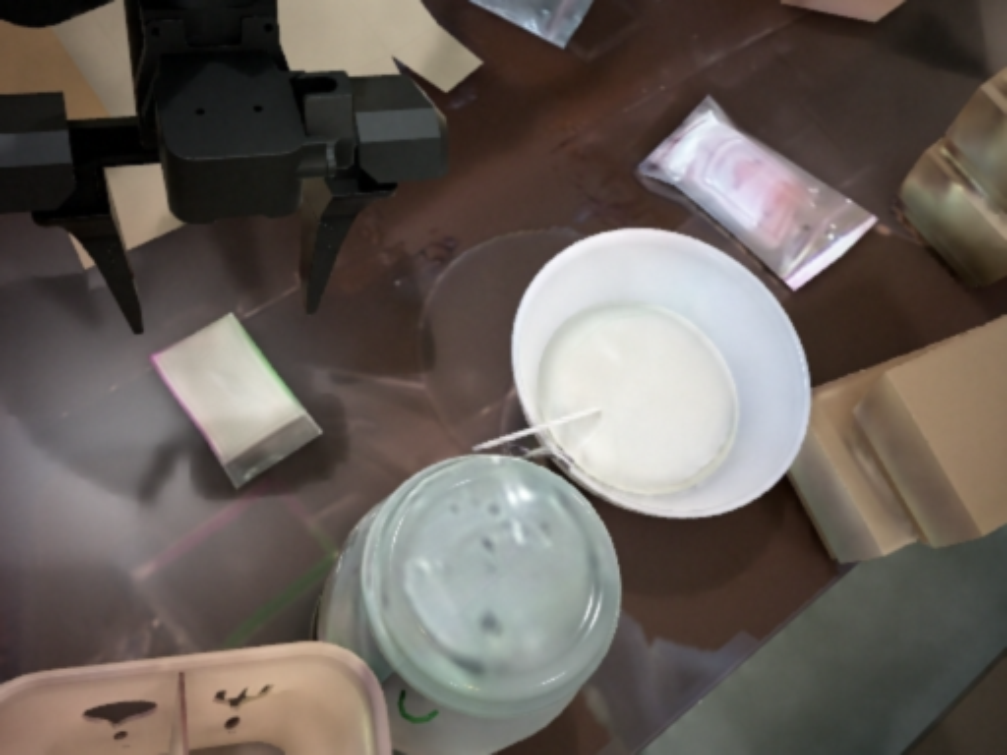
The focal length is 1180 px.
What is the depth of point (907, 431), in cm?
52.2
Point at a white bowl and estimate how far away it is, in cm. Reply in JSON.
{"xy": [728, 315], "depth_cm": 59.2}
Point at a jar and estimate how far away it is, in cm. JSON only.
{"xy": [429, 575], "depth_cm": 39.3}
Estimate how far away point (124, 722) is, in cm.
41.6
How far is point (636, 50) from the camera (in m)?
0.694
